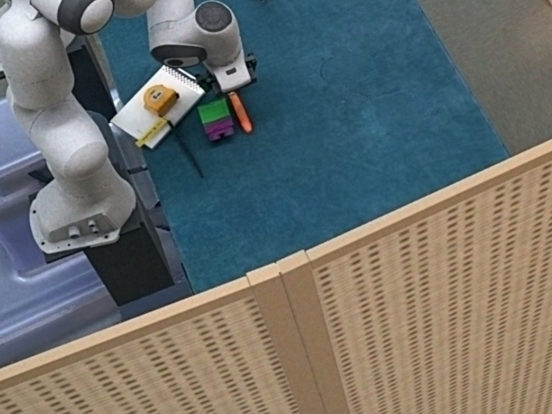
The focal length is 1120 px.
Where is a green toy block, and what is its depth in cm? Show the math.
Position in the image: (215, 114)
Opposite edges: (200, 115), (227, 106)
Apparent size = sqrt((227 - 200)^2 + (115 - 106)^2) = 28 px
True size: about 6.1 cm
Distance from the camera = focal length * true size / apparent size = 1120 * 6.1 / 28 = 244.0 cm
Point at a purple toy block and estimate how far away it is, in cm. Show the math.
Position in the image: (220, 126)
Opposite edges: (205, 132), (233, 124)
Apparent size = sqrt((233 - 205)^2 + (132 - 124)^2) = 29 px
True size: about 6.1 cm
Distance from the camera = focal length * true size / apparent size = 1120 * 6.1 / 29 = 235.6 cm
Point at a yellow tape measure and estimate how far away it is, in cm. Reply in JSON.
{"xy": [162, 99], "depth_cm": 245.9}
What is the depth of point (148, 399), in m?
1.370
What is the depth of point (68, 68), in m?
1.959
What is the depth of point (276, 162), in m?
2.399
